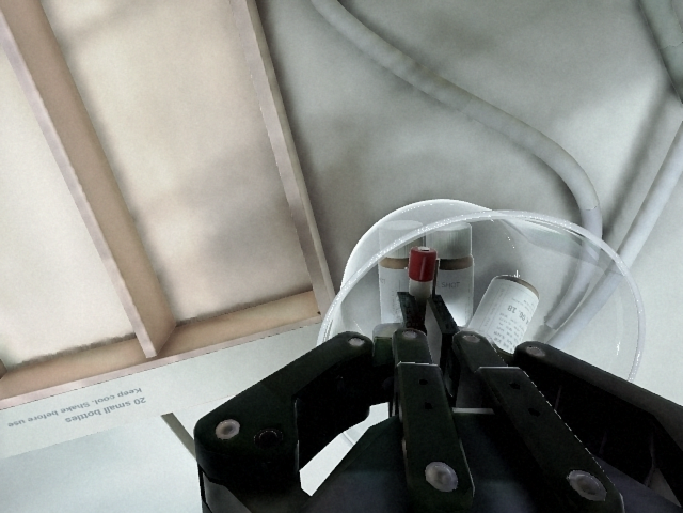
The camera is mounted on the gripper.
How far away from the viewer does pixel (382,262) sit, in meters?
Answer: 0.175 meters.
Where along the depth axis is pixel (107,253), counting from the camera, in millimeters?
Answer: 157 millimeters.
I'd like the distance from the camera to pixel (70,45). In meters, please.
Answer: 0.157 meters.
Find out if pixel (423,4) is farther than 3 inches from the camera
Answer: Yes.
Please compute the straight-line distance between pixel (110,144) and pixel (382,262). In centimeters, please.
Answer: 13.9 centimeters.
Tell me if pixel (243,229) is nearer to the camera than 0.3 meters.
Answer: Yes.
